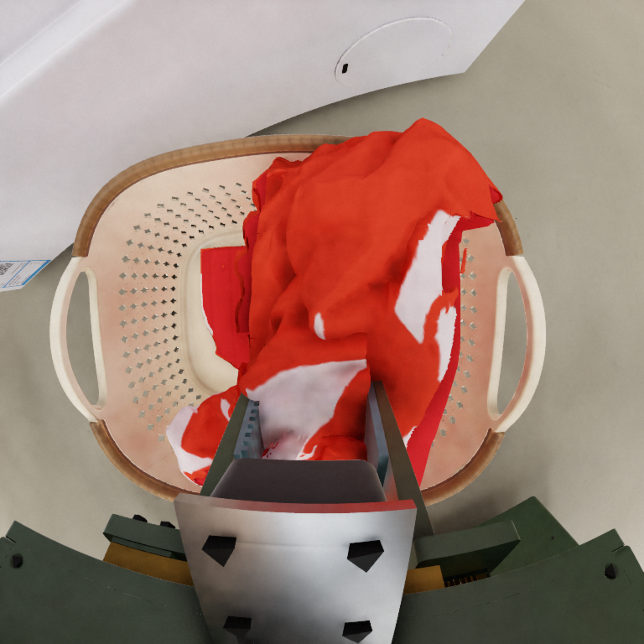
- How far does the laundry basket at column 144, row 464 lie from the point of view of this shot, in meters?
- ~0.197 meters
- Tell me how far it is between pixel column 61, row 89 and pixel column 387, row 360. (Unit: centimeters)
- ~20.9 centimeters
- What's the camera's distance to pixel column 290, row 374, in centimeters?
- ~11.2 centimeters
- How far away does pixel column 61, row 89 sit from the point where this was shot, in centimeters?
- ~9.4 centimeters
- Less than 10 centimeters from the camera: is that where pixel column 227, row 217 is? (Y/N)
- N
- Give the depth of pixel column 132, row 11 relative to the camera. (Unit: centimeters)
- ~7.6 centimeters
